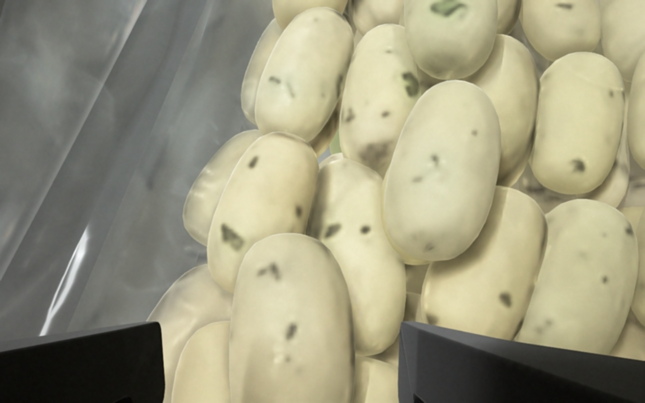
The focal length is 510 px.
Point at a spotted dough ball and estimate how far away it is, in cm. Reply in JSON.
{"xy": [302, 304], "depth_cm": 12.1}
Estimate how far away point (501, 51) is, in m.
0.180
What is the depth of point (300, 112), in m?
0.177
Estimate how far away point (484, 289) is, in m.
0.141
